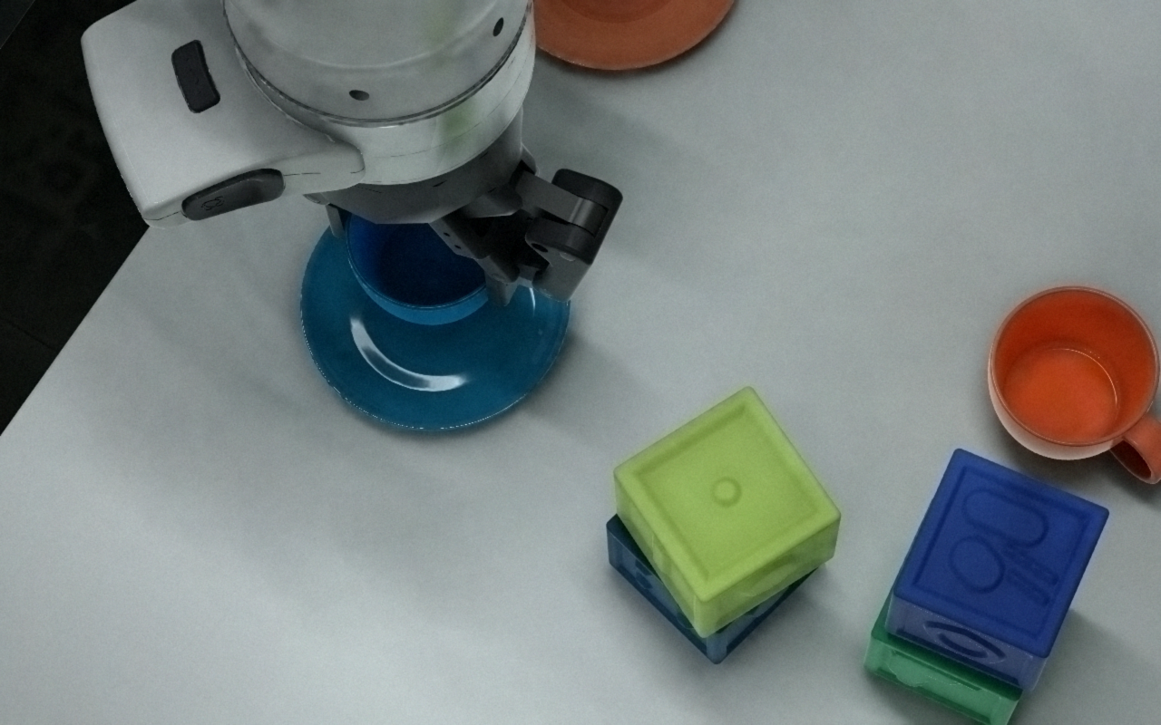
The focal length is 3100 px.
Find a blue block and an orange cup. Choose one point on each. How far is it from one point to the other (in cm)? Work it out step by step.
Blue block: pixel (954, 587), depth: about 98.8 cm
Orange cup: pixel (1051, 386), depth: about 111.4 cm
Offset in the image plane: about 8.0 cm
Depth offset = 111.4 - 98.8 = 12.6 cm
Straight-line distance = sqrt(offset in the image plane^2 + depth offset^2) = sqrt(8.0^2 + 12.6^2) = 14.9 cm
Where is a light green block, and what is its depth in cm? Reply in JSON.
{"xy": [711, 511], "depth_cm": 100.1}
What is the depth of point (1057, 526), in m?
0.994
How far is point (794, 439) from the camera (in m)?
1.115
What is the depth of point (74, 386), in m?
1.130
